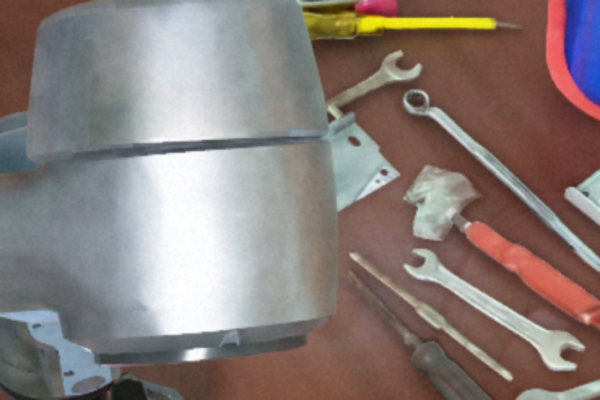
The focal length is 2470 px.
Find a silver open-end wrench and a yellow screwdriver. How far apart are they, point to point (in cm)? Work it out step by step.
Silver open-end wrench: at (436, 273), depth ≈ 155.3 cm
Yellow screwdriver: at (345, 30), depth ≈ 167.1 cm
Gap across the image ≈ 16.6 cm
Depth gap = 167.1 - 155.3 = 11.8 cm
Total distance = √(gap across the image² + depth gap²) = √(16.6² + 11.8²) = 20.4 cm
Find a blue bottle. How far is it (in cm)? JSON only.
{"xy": [592, 39], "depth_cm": 158.8}
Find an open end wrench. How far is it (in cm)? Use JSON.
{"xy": [376, 80], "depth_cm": 165.3}
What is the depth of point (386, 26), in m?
1.680
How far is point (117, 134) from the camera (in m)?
0.739
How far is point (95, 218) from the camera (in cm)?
74.2
